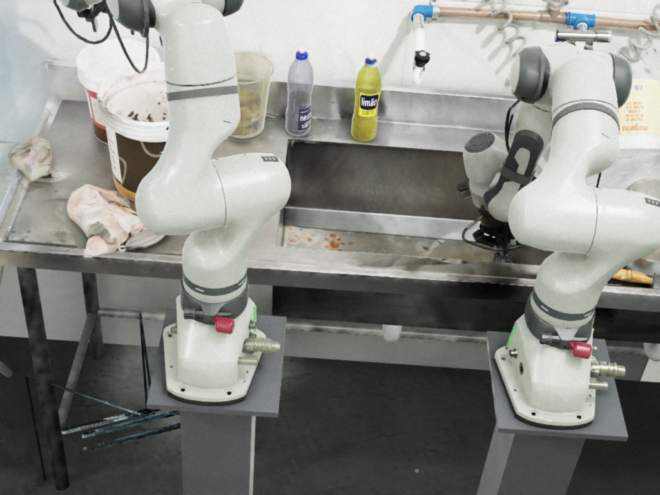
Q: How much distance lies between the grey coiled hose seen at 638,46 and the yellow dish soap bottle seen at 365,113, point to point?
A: around 62 cm
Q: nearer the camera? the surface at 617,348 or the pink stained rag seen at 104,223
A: the pink stained rag seen at 104,223
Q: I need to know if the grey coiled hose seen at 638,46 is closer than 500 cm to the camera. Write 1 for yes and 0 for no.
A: 1
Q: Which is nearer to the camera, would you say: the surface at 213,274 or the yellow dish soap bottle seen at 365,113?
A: the surface at 213,274
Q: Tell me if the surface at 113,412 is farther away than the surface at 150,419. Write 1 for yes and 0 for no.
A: 1
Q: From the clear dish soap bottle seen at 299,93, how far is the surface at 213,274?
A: around 77 cm
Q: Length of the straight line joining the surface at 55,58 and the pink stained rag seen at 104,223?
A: around 56 cm
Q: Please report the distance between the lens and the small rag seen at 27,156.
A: around 223 cm
